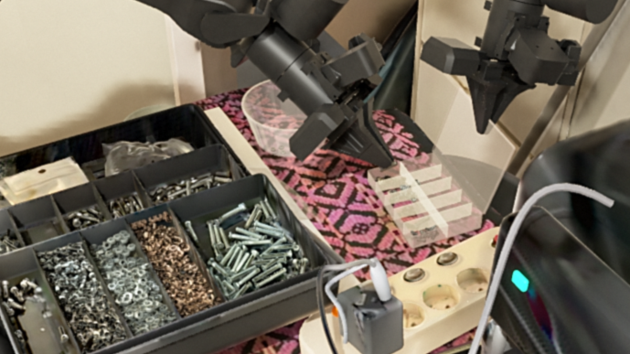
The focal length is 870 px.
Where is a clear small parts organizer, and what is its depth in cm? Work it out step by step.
Pixel: (458, 194)
Edge pixels: (396, 224), (499, 129)
Span in pixels = √((499 - 396)² + (224 - 129)²) = 140 px
True span ≈ 16.1 cm
Depth = focal length × true span / span in pixels = 870 × 16.1 / 140 = 100.1 cm
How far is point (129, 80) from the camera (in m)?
1.783
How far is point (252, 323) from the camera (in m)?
0.803
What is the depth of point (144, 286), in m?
0.788
